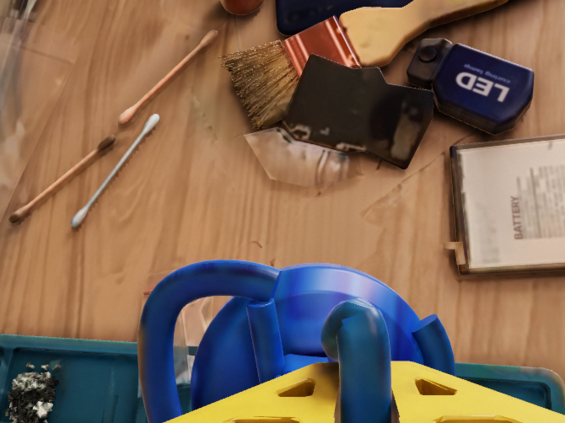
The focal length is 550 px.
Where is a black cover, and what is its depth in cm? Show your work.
Location: (382, 125)
Edges: (293, 91), (427, 128)
Span in the image = √((427 − 293)² + (128 − 91)²) = 139 px
Actual span ≈ 6.7 cm
Distance = focal length × actual span ÷ span in the image = 550 × 6.7 ÷ 139 = 26.5 cm
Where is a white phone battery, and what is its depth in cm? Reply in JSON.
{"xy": [521, 229], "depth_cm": 23.3}
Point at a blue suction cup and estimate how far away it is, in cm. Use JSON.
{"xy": [366, 333], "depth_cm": 7.5}
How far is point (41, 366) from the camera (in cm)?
26.0
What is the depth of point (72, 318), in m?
0.270
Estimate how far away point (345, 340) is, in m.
0.075
